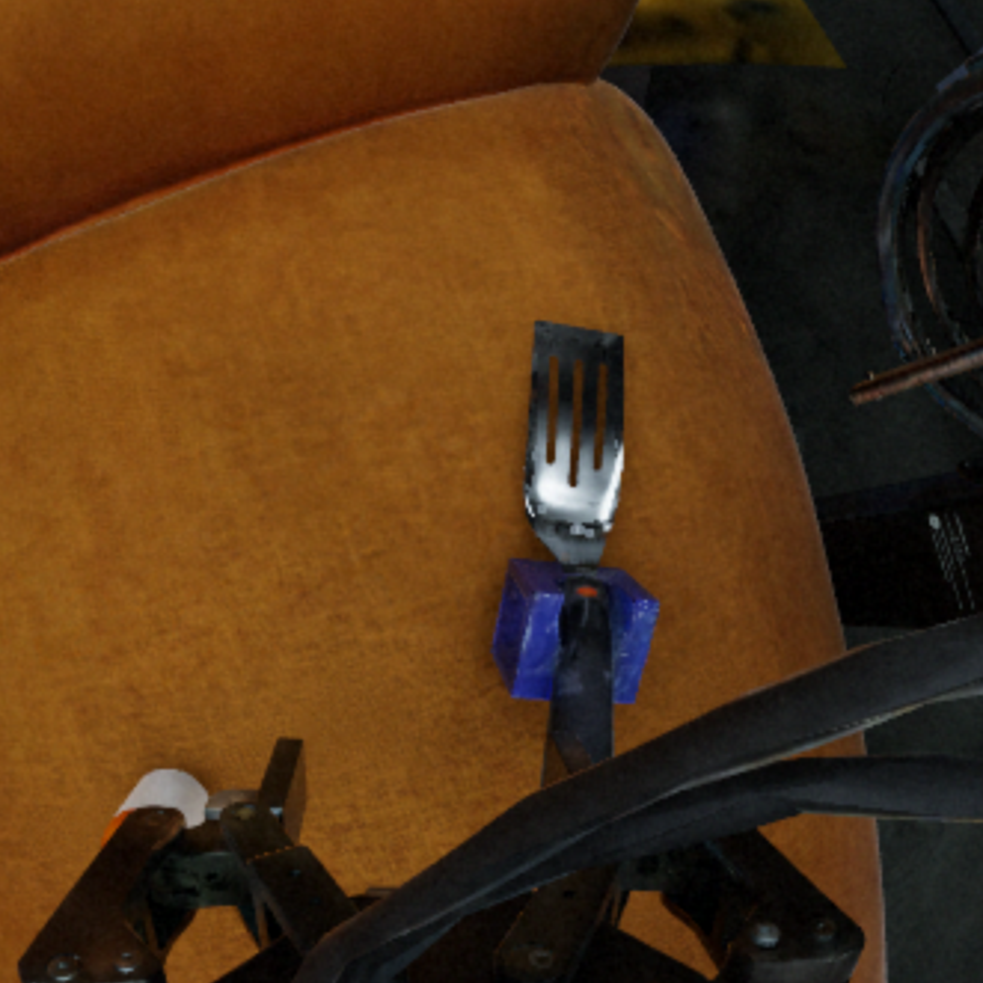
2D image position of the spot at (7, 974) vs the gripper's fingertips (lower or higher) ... Lower
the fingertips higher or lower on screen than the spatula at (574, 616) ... Lower
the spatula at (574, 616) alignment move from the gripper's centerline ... Right 2.1 inches, up 1.0 inches
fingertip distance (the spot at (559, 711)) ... 2.4 inches
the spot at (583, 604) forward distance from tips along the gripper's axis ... 2.4 inches
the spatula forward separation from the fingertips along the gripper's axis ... 2.2 inches
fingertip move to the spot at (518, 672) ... Right 1.3 inches, up 0.2 inches, forward 2.0 inches
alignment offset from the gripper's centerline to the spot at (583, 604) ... Right 2.3 inches, up 1.1 inches
